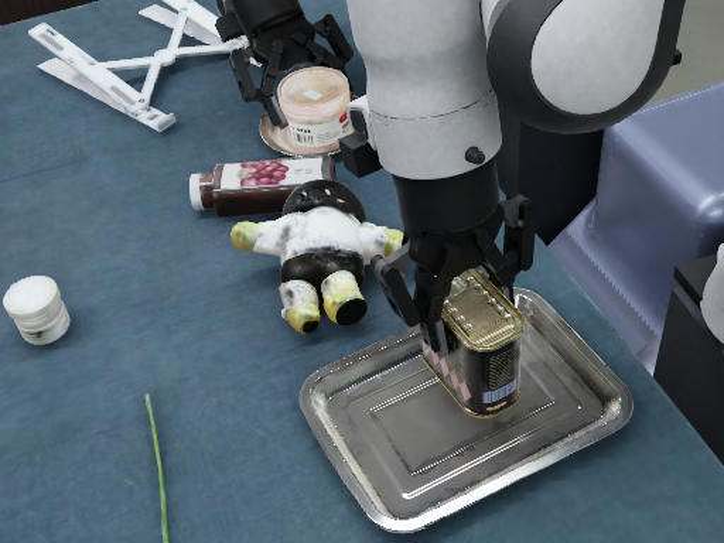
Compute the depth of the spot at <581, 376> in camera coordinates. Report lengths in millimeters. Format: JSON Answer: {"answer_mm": 813}
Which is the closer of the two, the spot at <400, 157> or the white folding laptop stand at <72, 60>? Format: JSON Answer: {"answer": "spot at <400, 157>"}
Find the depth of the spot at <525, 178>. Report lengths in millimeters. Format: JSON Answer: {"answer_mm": 1235}
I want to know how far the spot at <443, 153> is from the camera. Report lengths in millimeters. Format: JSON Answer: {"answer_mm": 597}
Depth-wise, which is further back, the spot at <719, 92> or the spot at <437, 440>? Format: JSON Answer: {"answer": "spot at <719, 92>"}
